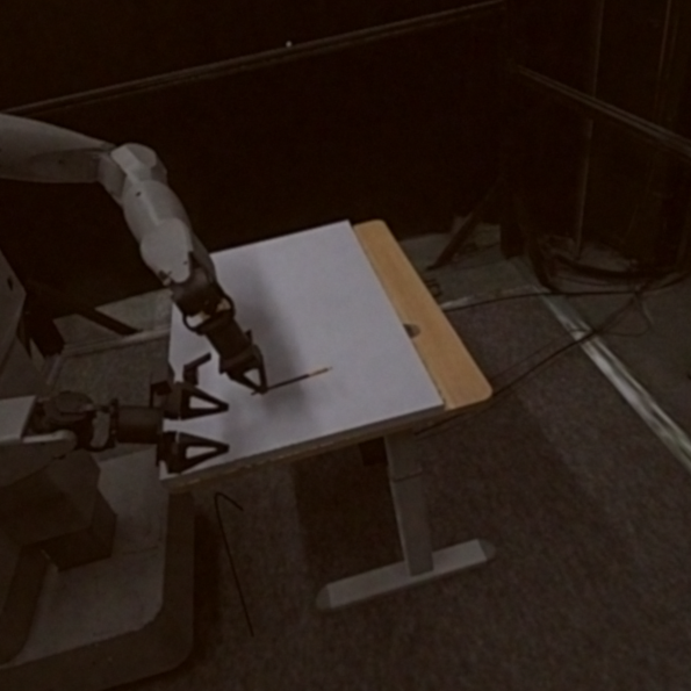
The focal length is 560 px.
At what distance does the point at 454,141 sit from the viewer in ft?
7.479

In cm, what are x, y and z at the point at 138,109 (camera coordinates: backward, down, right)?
(-219.2, -92.4, -81.0)

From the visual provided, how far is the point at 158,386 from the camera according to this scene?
763 millimetres

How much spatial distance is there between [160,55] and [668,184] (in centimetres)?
189.9

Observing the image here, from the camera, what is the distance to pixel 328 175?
7.983 ft

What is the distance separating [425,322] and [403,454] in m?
0.289

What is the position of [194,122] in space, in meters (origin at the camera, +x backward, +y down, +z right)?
(-2.243, -0.895, -0.605)

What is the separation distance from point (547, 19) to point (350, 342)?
1732 mm

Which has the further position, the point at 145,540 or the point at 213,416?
the point at 145,540

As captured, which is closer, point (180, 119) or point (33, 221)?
point (180, 119)

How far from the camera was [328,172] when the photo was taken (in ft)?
7.958

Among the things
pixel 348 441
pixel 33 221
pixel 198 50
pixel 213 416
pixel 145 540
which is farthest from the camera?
pixel 33 221

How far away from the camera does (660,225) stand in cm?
206.3

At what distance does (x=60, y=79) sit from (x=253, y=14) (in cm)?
77.4

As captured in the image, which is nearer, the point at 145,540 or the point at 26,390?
the point at 26,390

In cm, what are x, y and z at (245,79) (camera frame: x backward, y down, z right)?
(-218.2, -103.9, -39.0)

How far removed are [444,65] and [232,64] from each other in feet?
2.749

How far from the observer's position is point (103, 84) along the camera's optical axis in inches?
83.43

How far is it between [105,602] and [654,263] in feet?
6.989

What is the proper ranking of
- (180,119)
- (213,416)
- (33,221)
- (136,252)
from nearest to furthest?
(213,416)
(180,119)
(33,221)
(136,252)

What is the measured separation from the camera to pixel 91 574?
4.070 feet

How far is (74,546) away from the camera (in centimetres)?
122.1

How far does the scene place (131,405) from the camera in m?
0.813
